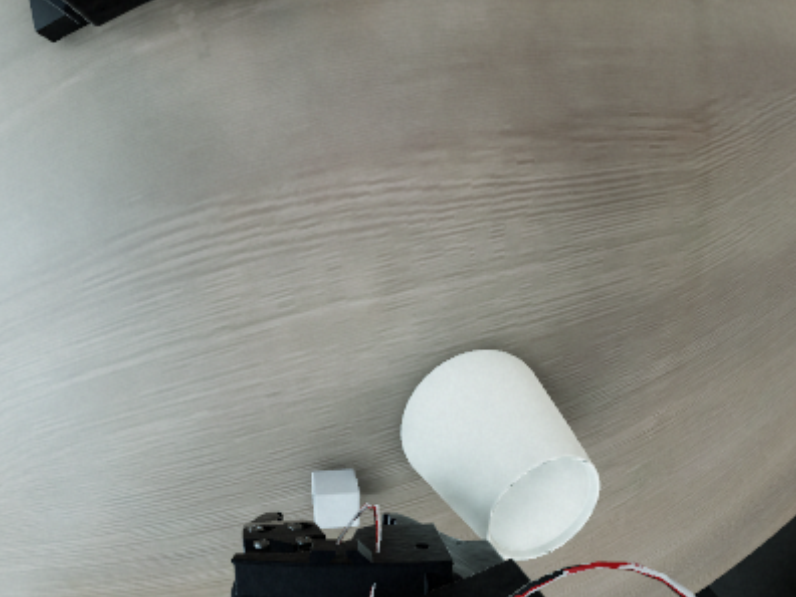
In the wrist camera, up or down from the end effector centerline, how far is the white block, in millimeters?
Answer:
up 5
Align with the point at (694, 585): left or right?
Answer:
right
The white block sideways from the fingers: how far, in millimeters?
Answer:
left 4
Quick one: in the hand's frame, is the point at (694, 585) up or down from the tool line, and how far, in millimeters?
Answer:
down 154
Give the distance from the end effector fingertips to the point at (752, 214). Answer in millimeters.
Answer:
295
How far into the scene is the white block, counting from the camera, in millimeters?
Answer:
189
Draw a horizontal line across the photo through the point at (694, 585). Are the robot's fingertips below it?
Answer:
no
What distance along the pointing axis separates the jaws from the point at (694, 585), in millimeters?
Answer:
139
